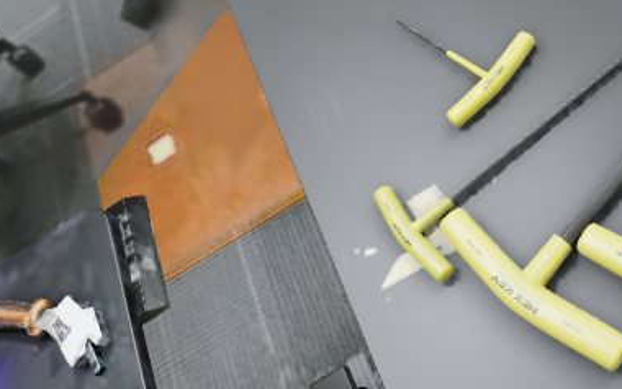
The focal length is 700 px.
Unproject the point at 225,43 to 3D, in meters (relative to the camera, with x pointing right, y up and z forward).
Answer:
(-0.200, 0.359, 1.671)

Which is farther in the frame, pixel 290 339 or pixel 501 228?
pixel 290 339

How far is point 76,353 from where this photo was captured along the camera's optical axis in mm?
526

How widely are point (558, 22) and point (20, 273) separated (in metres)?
0.46

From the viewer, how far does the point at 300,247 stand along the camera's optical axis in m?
1.39

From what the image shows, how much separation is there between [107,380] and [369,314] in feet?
0.65

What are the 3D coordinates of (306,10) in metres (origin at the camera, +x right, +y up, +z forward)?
(-0.003, 0.153, 0.578)

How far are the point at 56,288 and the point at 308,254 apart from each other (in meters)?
0.82

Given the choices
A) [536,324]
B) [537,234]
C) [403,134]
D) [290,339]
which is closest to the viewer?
[536,324]

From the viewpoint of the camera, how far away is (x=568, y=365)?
38.7cm

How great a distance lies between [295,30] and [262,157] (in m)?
0.92

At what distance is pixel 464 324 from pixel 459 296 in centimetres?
1.7

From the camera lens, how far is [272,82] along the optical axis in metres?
0.57

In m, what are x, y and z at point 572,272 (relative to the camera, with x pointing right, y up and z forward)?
(0.154, -0.046, 0.403)

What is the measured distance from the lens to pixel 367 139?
50.4cm

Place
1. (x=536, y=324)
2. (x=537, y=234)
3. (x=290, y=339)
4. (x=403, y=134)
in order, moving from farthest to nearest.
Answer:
(x=290, y=339)
(x=403, y=134)
(x=537, y=234)
(x=536, y=324)

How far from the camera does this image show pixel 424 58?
50.6 centimetres

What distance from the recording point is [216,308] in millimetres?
1427

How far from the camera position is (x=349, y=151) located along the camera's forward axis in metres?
0.51

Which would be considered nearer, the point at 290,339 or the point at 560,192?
the point at 560,192

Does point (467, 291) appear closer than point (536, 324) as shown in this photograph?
No

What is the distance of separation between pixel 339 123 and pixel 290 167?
3.054ft

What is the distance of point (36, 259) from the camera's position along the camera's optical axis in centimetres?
59.4
